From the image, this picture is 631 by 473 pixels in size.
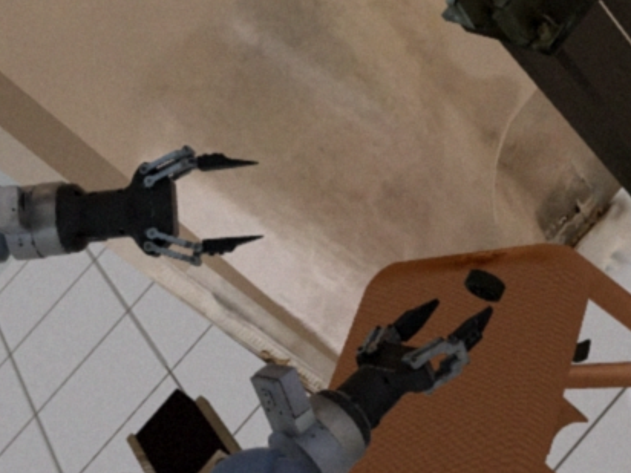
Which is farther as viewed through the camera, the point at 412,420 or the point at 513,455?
the point at 412,420

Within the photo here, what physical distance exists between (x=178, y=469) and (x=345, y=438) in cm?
110.5

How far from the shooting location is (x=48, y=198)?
1.16m

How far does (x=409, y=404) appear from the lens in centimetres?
122.2

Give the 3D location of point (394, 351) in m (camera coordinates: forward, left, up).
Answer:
(1.155, -0.076, -0.111)

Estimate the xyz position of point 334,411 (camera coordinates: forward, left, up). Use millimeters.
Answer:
(1073, -17, -157)

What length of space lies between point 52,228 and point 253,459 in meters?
0.31

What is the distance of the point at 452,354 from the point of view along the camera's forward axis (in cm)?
113.8

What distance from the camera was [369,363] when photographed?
1.15 metres

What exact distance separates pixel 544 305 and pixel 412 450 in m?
0.20

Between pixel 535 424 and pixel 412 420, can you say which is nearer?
pixel 535 424

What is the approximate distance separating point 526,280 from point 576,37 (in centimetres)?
25.1

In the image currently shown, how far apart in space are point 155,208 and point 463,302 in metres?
0.34

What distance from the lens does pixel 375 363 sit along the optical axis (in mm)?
1149

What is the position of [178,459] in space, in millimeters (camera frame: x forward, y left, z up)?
(2128, 244, -397)

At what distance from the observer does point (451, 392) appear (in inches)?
46.97

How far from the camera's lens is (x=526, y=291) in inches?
47.51

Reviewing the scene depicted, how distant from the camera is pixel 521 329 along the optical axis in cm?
117.9

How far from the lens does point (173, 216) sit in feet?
3.85

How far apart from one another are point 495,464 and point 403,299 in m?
0.27
